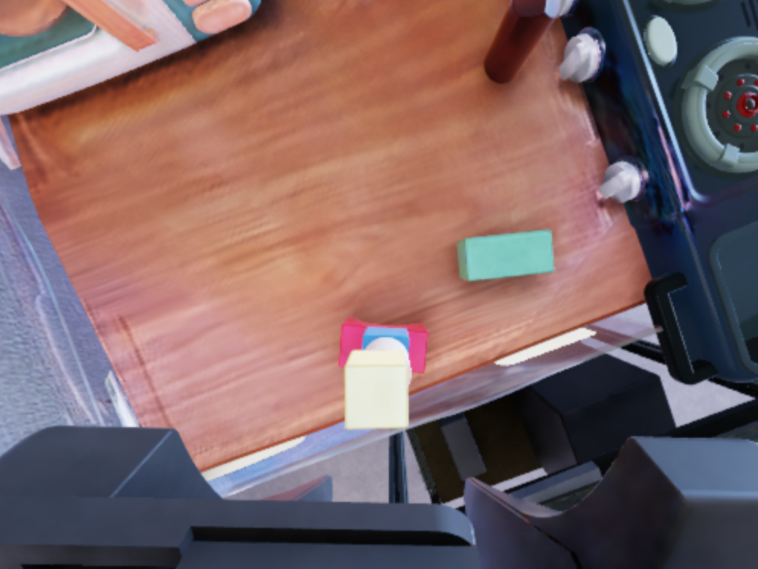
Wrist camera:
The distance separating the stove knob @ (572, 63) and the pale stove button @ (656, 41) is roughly 4.9 cm.
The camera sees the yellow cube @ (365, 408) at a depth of 16.3 cm.
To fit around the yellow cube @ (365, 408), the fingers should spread 2.8 cm.
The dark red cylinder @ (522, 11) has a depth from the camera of 20.1 cm.
